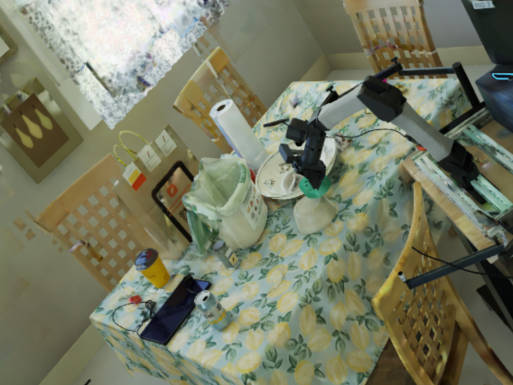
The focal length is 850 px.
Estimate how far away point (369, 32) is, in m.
3.690
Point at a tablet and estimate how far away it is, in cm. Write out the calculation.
Pixel: (164, 323)
Opposite edges: (151, 341), (199, 280)
Apparent size = sqrt((199 - 151)**2 + (341 - 280)**2) = 78 px
Real size ~ 26.0 cm
Distance = focal length * real size / apparent size = 850 * 26.0 / 78 = 283.3 cm
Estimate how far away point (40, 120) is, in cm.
400.9
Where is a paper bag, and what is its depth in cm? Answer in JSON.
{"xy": [158, 224], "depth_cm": 304.9}
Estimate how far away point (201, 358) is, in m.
2.586
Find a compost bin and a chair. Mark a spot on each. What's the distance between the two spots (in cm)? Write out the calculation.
Compost bin: pixel (228, 204), depth ~ 279.6 cm
Chair: pixel (109, 165), depth ~ 362.3 cm
Offset in the image plane ~ 55.6 cm
Depth offset = 362.3 - 279.6 = 82.7 cm
Distance = sqrt(offset in the image plane**2 + depth offset**2) = sqrt(55.6**2 + 82.7**2) = 99.7 cm
